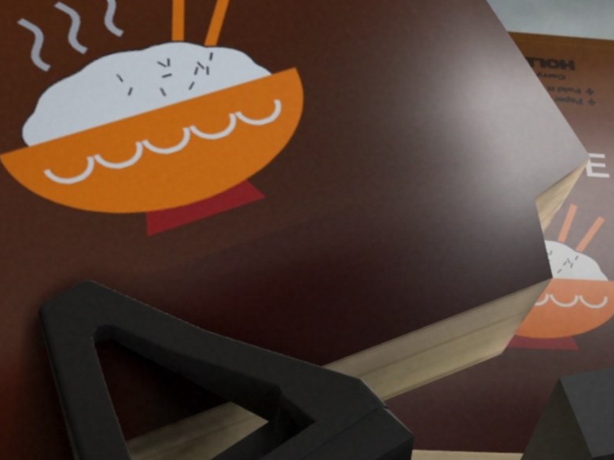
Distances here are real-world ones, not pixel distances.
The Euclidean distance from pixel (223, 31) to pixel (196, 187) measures 5 centimetres.
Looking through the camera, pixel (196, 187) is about 36 centimetres away.
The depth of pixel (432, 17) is 40 centimetres.
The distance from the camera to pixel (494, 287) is 36 centimetres.
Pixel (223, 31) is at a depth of 39 centimetres.
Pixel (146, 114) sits 37 centimetres from the camera.
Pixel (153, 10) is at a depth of 39 centimetres.
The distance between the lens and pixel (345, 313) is 35 centimetres.
